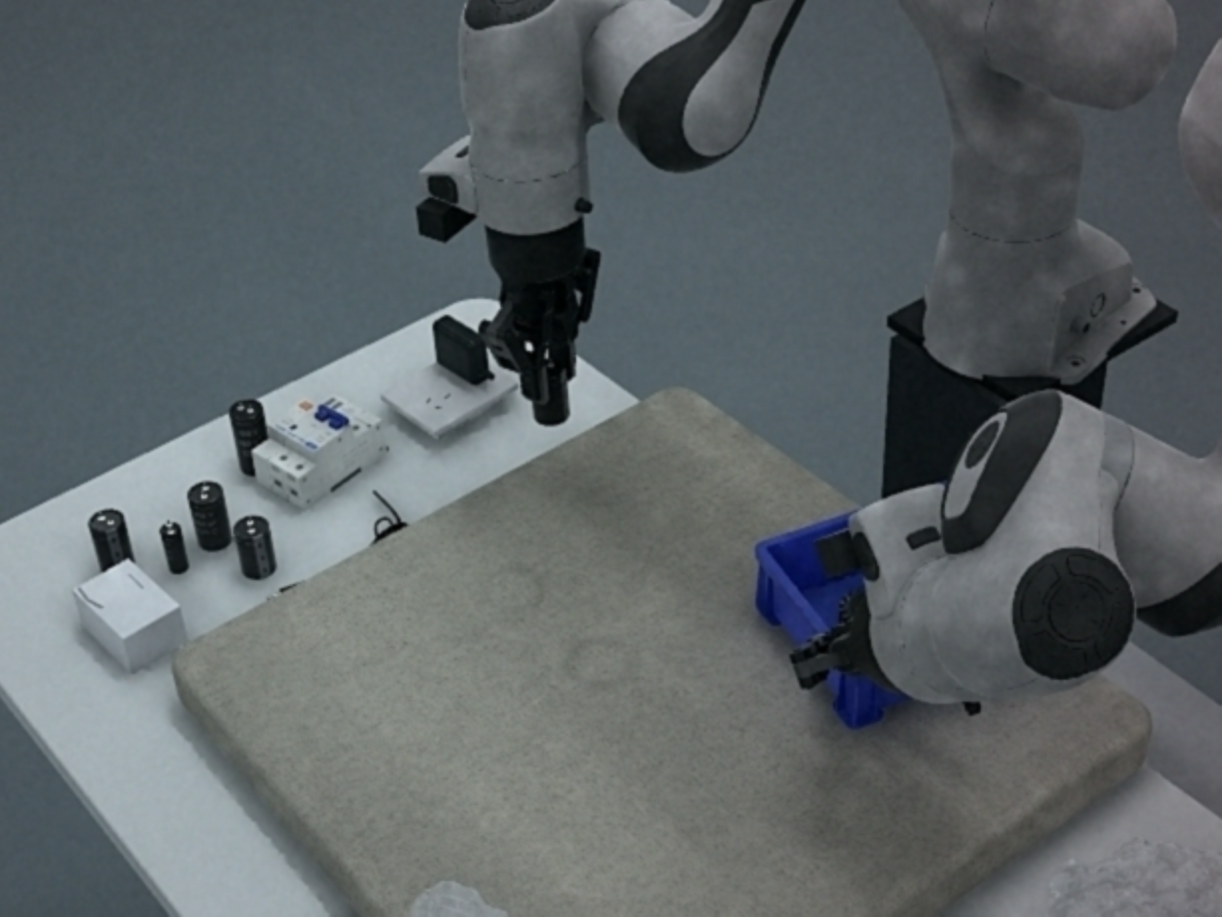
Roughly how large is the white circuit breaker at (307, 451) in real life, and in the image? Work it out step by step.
True span ≈ 11.1 cm
Opposite edges: (261, 486), (365, 410)
Apparent span = sqrt((365 - 261)^2 + (486 - 410)^2) = 129 px
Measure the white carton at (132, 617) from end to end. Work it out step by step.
True span ≈ 8.8 cm
Opposite edges: (93, 578), (169, 653)
Apparent span = sqrt((169 - 93)^2 + (653 - 578)^2) = 107 px
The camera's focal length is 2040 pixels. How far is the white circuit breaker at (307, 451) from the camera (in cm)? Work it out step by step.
Distance = focal length * true span / apparent span = 2040 * 11.1 / 129 = 175.5 cm
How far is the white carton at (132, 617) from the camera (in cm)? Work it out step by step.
Distance = focal length * true span / apparent span = 2040 * 8.8 / 107 = 167.8 cm
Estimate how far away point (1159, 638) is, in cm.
251.7
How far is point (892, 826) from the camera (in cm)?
136.0
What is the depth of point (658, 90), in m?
1.396
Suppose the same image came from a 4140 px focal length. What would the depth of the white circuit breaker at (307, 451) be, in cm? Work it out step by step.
Distance = focal length * true span / apparent span = 4140 * 11.1 / 129 = 356.2 cm
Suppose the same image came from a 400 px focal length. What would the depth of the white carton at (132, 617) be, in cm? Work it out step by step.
Distance = focal length * true span / apparent span = 400 * 8.8 / 107 = 32.9 cm
